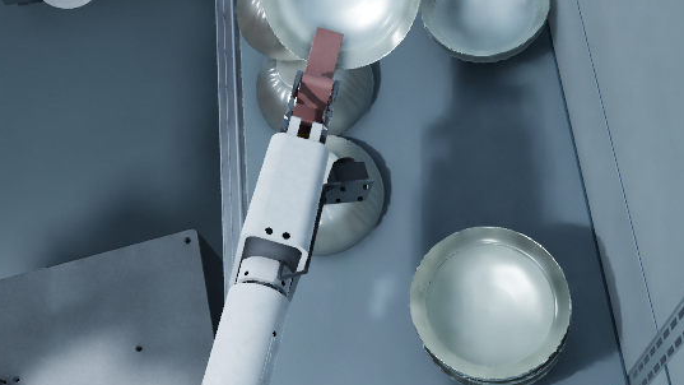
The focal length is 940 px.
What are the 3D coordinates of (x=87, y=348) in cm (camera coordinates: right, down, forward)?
(-42.6, 26.1, 156.5)

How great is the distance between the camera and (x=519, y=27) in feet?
2.911

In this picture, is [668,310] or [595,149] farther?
[595,149]

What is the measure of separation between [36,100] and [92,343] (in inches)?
35.41

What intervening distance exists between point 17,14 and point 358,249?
1807 millimetres

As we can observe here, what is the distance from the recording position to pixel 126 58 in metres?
2.256

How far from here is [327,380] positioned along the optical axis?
818 mm

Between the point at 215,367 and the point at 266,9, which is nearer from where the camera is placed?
the point at 215,367

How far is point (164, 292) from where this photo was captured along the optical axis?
1.581 m

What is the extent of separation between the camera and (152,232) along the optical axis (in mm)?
2067

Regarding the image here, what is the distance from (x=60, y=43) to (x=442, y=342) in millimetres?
1824

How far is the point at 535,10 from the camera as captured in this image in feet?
2.881

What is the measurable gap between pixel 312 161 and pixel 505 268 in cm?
21.6

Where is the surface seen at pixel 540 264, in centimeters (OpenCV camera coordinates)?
(14.9, 5.4, 73.7)

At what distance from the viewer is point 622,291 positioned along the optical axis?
756mm

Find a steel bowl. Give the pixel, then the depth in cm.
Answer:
(513, 293), 75.1 cm

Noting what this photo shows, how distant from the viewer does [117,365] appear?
5.072 feet

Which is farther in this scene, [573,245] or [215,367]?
[573,245]
